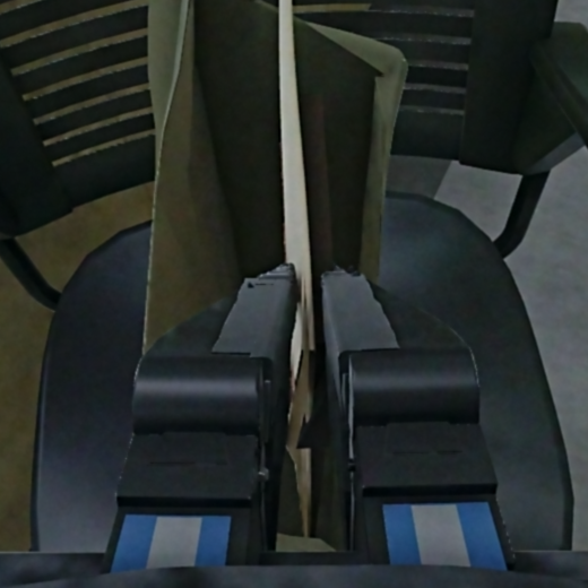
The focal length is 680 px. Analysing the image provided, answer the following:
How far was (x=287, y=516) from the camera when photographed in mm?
600

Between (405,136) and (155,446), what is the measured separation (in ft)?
1.933

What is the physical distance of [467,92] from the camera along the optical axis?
575 millimetres

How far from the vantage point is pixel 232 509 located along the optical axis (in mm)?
84

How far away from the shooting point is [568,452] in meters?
1.180

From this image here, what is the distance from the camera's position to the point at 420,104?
60.3cm

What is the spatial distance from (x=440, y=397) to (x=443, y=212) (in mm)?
638

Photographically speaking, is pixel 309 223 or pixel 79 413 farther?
pixel 79 413

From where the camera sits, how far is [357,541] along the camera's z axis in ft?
0.310

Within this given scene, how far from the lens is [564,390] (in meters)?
1.231

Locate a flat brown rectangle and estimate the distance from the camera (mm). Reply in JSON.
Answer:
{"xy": [310, 153], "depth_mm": 171}

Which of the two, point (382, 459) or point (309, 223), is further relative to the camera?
point (309, 223)

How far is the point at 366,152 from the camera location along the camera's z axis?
1.122ft

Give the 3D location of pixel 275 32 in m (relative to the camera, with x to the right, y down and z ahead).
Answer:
(-0.008, -0.111, 0.285)

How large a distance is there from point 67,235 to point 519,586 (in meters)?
0.837

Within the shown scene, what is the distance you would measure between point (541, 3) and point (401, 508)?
49.2 centimetres

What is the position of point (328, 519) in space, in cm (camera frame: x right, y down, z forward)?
(3.1, 20.0, 60.1)

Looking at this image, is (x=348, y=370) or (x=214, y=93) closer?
(x=348, y=370)
